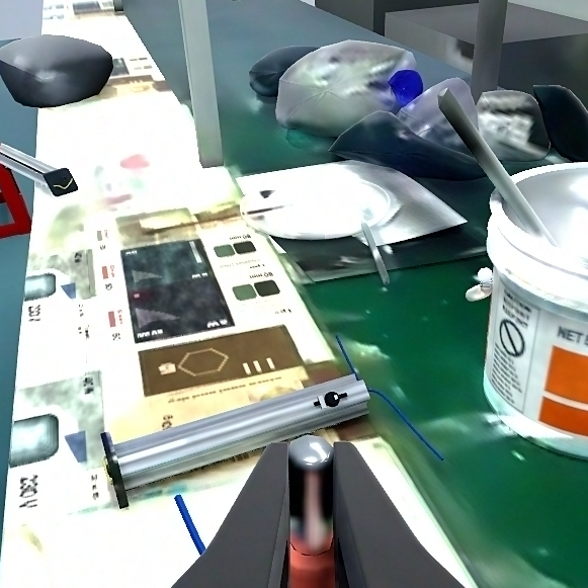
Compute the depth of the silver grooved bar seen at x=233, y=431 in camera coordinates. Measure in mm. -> 592 millimeters
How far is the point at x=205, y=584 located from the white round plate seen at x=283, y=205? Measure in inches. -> 40.6 inches
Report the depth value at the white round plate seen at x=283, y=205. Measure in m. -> 1.084 meters
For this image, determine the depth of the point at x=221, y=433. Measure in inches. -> 23.2 inches
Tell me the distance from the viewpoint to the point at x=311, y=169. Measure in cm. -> 122.4 centimeters
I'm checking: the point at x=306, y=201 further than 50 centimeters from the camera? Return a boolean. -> true
